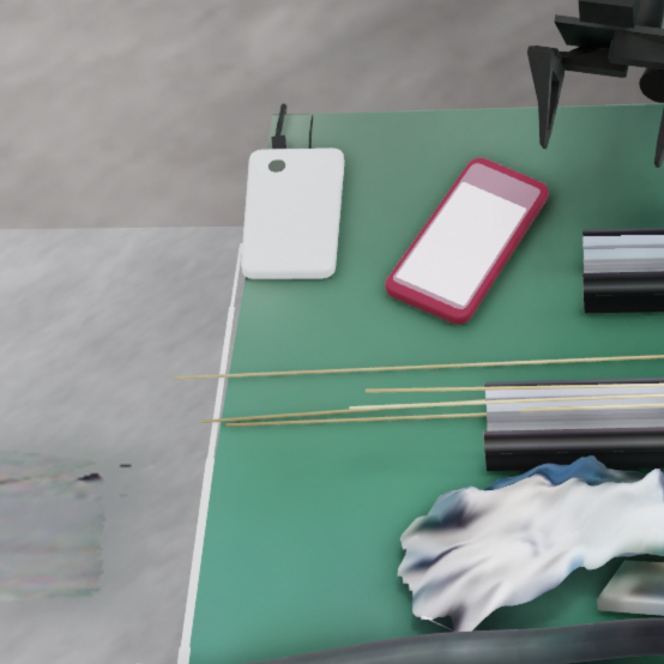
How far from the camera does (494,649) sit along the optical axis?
60.75 inches

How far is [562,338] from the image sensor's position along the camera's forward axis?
1.772 m

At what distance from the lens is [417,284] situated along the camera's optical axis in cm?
181.6

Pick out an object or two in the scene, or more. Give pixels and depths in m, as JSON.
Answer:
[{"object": "smartphone", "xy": [465, 224], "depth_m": 1.858}, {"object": "black rail fixture", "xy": [625, 278], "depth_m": 1.752}, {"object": "white work glove", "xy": [477, 563], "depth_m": 1.592}, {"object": "white power bank", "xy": [290, 229], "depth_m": 1.878}]

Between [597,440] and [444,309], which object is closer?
[597,440]

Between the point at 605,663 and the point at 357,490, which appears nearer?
the point at 605,663

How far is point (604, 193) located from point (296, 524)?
434mm

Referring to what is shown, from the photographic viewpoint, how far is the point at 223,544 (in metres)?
1.666

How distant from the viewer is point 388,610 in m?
1.607

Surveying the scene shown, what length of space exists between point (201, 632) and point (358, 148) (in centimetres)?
53.8

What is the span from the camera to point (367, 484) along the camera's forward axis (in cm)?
169.1

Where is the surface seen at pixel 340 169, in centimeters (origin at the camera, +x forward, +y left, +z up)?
(192.4, -0.8, 14.6)

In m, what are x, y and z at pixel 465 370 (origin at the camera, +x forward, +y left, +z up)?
(1.760, -0.109, -0.032)

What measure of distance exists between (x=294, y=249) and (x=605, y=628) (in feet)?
1.608

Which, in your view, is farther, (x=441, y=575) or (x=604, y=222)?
(x=604, y=222)

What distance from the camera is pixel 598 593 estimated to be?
62.84 inches

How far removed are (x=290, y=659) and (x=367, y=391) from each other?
0.754 feet

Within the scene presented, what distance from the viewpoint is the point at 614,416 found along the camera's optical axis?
1.701 meters
